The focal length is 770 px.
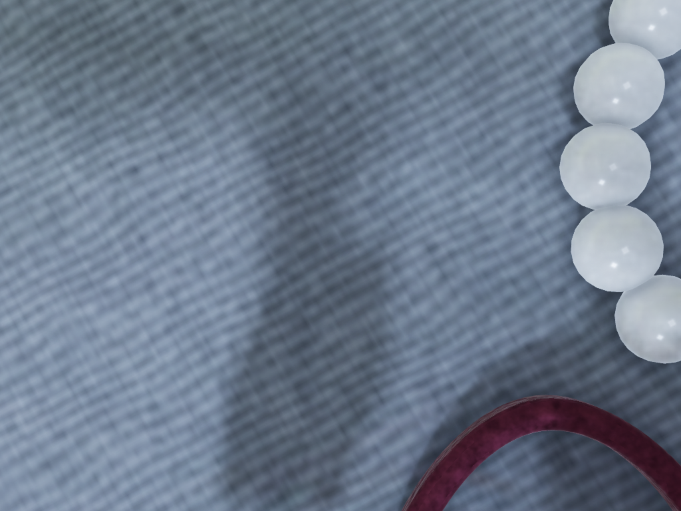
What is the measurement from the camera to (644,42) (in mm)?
96

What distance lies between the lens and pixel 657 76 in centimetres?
9.4

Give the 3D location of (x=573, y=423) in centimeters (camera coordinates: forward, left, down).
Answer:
(9.4, -2.9, 2.1)

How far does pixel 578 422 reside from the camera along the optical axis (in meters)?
0.094

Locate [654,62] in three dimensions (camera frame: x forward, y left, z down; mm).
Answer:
(94, -39, -24)

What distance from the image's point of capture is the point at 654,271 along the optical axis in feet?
0.308

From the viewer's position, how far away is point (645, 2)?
94mm

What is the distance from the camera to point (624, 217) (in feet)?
0.305

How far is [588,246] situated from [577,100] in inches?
0.76

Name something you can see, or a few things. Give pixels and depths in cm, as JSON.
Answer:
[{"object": "white bead bracelet", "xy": [617, 241], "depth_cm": 9.2}, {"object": "maroon hair tie", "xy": [428, 496], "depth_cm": 9.4}]

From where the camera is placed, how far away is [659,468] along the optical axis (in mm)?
93

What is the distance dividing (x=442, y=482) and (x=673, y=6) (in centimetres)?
6.5

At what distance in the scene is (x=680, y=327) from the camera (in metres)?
0.091
